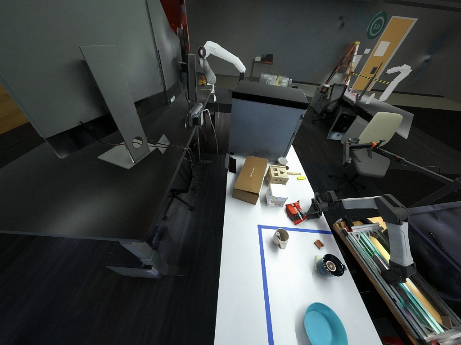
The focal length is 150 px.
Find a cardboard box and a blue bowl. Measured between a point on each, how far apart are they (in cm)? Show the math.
Cardboard box: pixel (251, 191), depth: about 103.0 cm
Blue bowl: pixel (319, 326), depth: about 67.3 cm
Gap across the image: about 64.2 cm
Depth gap = 103.0 - 67.3 = 35.7 cm
Straight-line distance = sqrt(gap across the image^2 + depth gap^2) = sqrt(64.2^2 + 35.7^2) = 73.5 cm
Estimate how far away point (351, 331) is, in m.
0.67
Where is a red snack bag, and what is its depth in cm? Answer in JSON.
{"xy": [298, 214], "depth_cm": 101.5}
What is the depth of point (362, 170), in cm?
182.8
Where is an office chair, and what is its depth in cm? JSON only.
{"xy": [366, 157], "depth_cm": 203.5}
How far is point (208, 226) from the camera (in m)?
1.72
